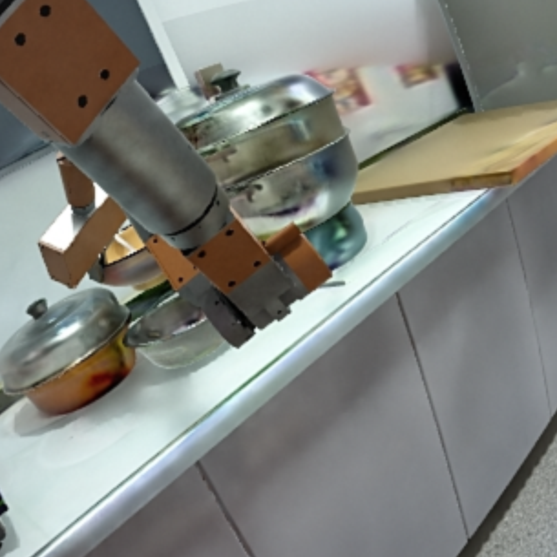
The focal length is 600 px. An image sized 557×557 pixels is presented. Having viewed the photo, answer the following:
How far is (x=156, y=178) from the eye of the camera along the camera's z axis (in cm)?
37.9

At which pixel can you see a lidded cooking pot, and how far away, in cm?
(41, 347), 87.5 cm

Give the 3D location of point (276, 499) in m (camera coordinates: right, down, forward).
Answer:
(-0.002, 0.325, 0.835)

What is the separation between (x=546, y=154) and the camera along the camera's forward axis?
1.28 metres

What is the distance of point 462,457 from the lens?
3.838 ft

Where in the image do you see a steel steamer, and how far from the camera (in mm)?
[254, 114], 956 mm

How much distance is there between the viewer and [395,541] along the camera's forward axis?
1021mm

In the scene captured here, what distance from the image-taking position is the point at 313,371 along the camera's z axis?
0.89 metres

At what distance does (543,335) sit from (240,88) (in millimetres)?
960

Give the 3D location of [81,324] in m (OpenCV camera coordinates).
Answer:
(-0.312, 0.066, 0.905)

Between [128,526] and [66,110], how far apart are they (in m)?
0.55

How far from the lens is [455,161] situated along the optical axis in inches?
56.36

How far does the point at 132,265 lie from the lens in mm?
888

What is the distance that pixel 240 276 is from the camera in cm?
48.2

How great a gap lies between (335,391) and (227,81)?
593 millimetres
